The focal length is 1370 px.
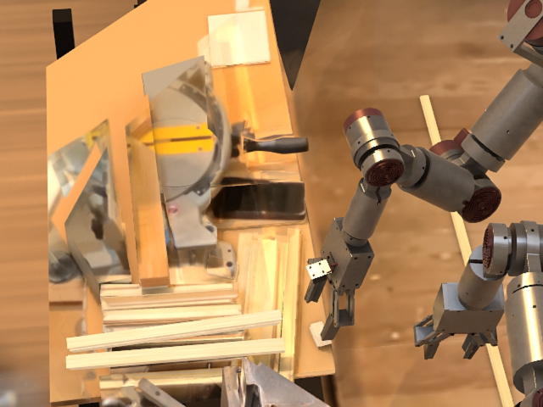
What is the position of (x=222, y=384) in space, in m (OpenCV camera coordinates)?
(-0.066, 0.246, 1.862)

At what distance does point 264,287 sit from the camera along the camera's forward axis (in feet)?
7.688

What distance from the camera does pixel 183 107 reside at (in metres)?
2.545

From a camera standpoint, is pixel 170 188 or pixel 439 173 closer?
pixel 439 173

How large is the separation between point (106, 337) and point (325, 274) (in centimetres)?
36.4

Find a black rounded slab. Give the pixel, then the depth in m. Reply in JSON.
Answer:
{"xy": [241, 207], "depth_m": 2.477}

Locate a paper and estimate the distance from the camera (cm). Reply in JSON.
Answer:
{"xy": [249, 37], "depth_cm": 278.9}

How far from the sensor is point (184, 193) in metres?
2.409

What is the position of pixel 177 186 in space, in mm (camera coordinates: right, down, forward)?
(-165, -29, 2416)

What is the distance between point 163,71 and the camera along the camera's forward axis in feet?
8.545

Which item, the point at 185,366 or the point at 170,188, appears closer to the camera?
the point at 185,366

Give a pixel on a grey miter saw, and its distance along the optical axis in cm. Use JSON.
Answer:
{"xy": [158, 156], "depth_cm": 246.0}

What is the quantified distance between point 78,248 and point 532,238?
3.147 ft

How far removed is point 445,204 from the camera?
211.9 cm

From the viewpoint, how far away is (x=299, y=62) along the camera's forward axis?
2993mm

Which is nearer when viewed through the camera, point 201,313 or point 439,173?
point 439,173

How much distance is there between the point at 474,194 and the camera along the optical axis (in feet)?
7.098

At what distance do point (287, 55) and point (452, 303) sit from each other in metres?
1.271

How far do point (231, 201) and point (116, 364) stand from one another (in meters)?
0.449

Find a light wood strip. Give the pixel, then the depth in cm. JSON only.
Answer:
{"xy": [176, 331], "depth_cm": 219.4}

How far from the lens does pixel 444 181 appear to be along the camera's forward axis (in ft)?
6.832
